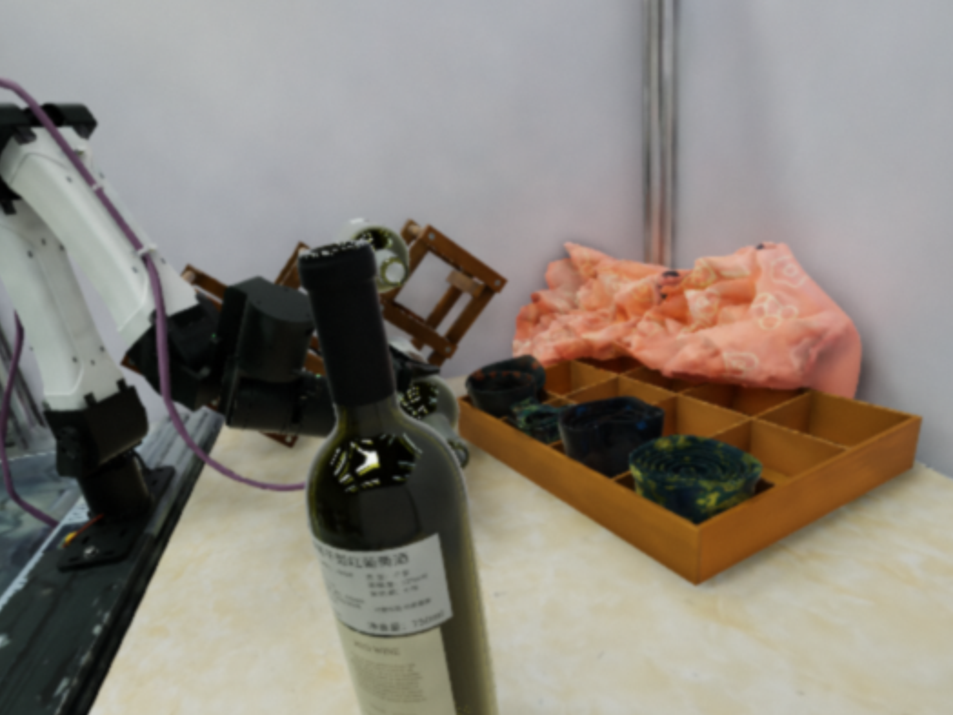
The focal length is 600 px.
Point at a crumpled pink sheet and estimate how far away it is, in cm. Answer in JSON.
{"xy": [633, 310], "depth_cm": 75.6}
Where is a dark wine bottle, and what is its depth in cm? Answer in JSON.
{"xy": [368, 561], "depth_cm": 24.7}
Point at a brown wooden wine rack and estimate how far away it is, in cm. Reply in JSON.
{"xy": [457, 255], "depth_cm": 73.5}
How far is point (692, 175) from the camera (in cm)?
83.1
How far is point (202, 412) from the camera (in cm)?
96.4
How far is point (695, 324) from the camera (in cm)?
65.9
